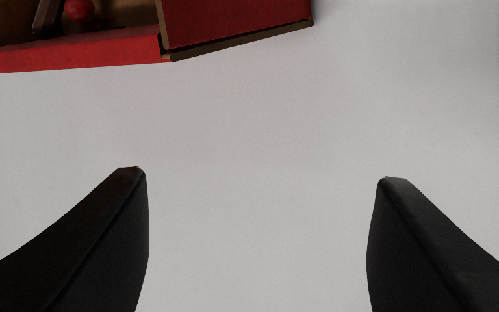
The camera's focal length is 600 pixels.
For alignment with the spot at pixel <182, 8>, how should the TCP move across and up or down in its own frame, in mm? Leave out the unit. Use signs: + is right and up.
-23, 20
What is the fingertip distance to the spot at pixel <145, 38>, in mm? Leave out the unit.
78
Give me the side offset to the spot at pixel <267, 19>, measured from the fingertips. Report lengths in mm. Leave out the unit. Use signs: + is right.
2
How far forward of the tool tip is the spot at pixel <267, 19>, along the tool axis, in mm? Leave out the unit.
101
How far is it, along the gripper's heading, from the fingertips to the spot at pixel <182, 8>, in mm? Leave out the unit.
72
